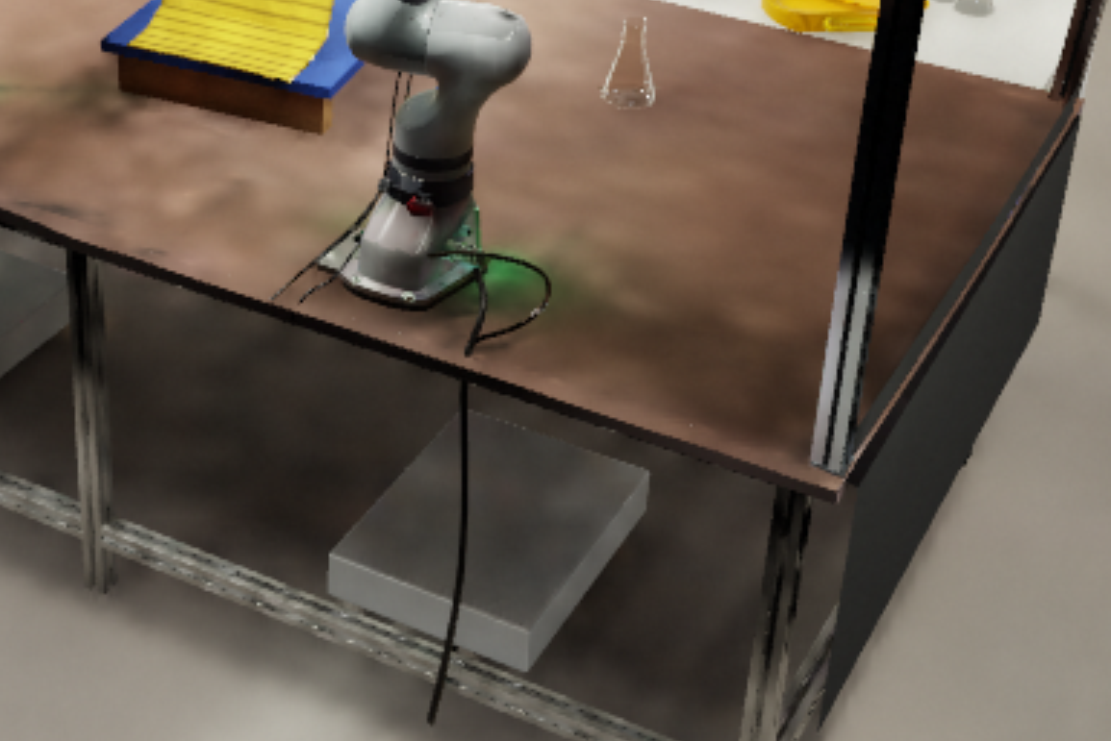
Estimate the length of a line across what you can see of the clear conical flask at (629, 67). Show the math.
Physical span ≈ 14.8 cm
Edges: (629, 18), (629, 109)
Span in pixels = 109 − 18 = 91 px
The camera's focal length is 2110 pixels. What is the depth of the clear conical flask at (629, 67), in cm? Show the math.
Distance = focal length × physical span / span in pixels = 2110 × 14.8 / 91 = 343.2 cm
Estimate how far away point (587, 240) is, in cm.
306.5
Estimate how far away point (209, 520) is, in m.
3.649
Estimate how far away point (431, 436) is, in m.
3.858
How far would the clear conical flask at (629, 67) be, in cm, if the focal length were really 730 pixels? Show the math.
Distance = focal length × physical span / span in pixels = 730 × 14.8 / 91 = 118.7 cm
